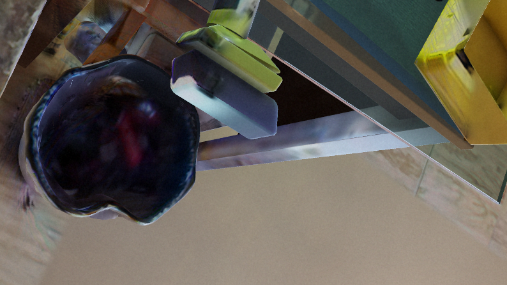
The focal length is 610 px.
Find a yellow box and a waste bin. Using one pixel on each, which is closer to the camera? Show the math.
Yellow box: at (481, 41), depth ≈ 63.7 cm
Waste bin: at (117, 119), depth ≈ 110.6 cm
Depths: 63.7 < 110.6
Answer: yellow box
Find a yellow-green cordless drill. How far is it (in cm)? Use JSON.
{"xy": [230, 80], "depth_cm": 50.2}
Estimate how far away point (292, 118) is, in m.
0.99
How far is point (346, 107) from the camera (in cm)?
87.7
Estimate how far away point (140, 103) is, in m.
1.04
